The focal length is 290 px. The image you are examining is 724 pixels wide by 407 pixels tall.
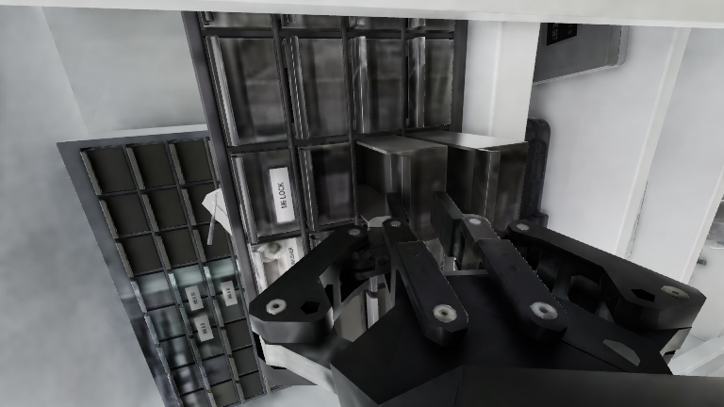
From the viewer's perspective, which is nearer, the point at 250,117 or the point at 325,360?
the point at 325,360

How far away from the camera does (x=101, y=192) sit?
0.354 m

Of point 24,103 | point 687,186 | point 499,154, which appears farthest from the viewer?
point 687,186

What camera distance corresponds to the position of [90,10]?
1.409ft

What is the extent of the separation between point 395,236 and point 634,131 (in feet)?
1.317

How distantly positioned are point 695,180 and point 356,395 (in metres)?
0.643

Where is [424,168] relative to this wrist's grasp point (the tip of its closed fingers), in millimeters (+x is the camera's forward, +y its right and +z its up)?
(9, 8, 25)

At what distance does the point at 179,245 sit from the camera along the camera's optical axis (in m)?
0.414

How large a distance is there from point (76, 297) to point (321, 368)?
1.572 ft

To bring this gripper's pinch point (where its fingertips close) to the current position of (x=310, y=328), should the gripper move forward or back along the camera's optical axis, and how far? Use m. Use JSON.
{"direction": "back", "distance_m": 0.095}

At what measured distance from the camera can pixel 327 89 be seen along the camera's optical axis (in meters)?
0.208

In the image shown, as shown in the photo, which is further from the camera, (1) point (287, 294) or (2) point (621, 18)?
(2) point (621, 18)

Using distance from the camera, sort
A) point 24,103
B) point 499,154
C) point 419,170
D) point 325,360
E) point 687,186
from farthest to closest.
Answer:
point 687,186
point 24,103
point 419,170
point 499,154
point 325,360

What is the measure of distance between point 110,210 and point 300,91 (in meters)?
0.344

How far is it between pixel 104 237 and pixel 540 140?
0.625m

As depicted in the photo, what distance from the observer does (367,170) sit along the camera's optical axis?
0.328m

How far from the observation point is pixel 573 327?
80 mm

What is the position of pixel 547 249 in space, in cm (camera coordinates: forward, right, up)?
(11.3, 7.2, -1.8)

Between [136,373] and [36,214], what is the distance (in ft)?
1.022

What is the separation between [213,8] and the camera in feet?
0.447

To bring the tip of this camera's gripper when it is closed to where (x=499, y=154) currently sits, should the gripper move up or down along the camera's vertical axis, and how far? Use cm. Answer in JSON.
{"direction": "up", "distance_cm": 2.9}

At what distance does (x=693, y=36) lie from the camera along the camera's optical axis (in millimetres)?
422

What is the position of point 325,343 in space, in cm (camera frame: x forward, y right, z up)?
(8.2, -1.0, -3.9)

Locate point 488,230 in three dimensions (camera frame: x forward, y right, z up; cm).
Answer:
(12.0, 5.3, -1.1)

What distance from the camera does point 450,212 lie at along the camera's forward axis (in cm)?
14.2

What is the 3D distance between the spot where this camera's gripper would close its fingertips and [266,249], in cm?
11.8

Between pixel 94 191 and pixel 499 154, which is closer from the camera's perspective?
pixel 499 154
